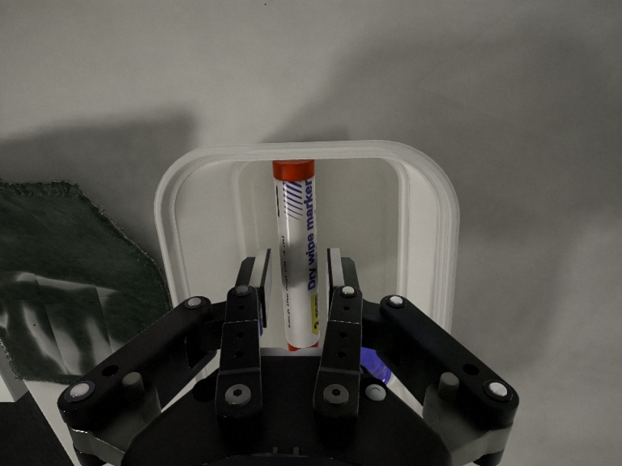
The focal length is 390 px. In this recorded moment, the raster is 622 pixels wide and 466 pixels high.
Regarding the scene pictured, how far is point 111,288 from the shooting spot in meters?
0.226

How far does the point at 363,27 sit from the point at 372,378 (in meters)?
0.134

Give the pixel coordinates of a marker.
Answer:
(300, 261)

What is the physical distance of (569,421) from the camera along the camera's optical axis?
0.231 meters

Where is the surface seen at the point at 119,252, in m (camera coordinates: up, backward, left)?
(-0.010, -0.201, 0.097)

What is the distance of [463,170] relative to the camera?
0.588ft

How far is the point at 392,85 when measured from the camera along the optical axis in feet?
0.552

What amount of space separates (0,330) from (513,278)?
0.989ft

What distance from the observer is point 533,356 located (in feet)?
0.707

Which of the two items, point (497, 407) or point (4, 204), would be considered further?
point (4, 204)

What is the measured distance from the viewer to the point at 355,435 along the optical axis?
10.1cm

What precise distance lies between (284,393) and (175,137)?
13.3 centimetres

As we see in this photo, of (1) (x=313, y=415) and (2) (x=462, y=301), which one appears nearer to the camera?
(1) (x=313, y=415)

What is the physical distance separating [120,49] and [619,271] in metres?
0.255

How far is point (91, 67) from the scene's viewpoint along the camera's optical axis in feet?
0.595

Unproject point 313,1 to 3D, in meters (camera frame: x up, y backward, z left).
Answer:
(0.094, -0.159, -0.001)

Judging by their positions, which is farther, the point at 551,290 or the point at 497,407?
the point at 551,290

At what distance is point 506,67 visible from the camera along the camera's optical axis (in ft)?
0.526
